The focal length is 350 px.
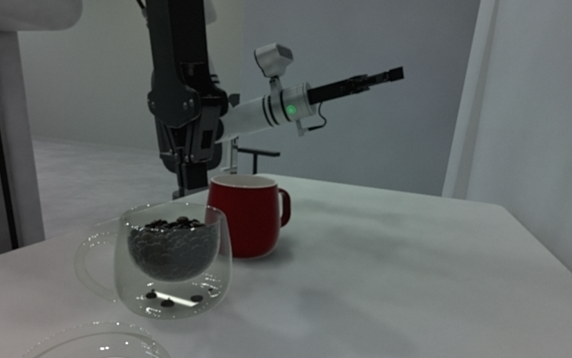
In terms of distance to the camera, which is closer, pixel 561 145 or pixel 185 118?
pixel 185 118

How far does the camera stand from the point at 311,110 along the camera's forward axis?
0.612 m

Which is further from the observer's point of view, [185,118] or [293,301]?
[293,301]

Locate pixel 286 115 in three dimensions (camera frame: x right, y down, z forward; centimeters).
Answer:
(-0.2, -10.5, 62.3)

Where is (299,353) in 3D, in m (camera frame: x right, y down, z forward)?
(0.009, 0.126, 0.239)

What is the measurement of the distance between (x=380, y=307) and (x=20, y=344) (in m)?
0.283

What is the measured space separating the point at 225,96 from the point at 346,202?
0.510 metres

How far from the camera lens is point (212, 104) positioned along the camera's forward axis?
24.1cm

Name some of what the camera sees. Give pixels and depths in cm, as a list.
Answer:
- red cup [261,227]: 38.3 cm

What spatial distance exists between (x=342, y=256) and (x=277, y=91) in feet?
1.068

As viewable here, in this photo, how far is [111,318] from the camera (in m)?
0.261

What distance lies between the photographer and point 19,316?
0.834ft

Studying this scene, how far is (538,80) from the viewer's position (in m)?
0.785

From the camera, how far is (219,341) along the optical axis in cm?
24.5

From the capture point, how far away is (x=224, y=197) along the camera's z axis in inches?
14.87

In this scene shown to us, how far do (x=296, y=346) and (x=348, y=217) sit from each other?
1.230 feet

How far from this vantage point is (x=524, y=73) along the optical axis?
90.7 cm
